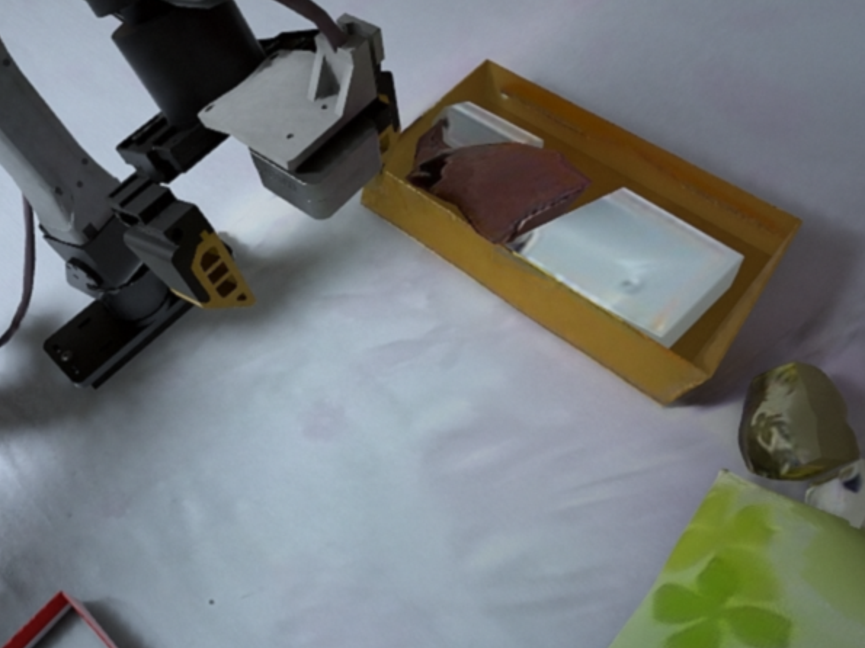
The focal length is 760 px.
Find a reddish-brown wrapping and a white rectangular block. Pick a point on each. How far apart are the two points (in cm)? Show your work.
Reddish-brown wrapping: pixel (511, 172), depth ≈ 72.2 cm
White rectangular block: pixel (612, 244), depth ≈ 68.1 cm
Difference across the image ≈ 10.8 cm
Depth difference = 72.2 - 68.1 = 4.1 cm
Straight-line distance = sqrt(difference across the image^2 + depth difference^2) = sqrt(10.8^2 + 4.1^2) = 11.6 cm
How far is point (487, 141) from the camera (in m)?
0.790
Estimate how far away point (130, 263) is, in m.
0.648
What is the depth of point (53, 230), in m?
0.620
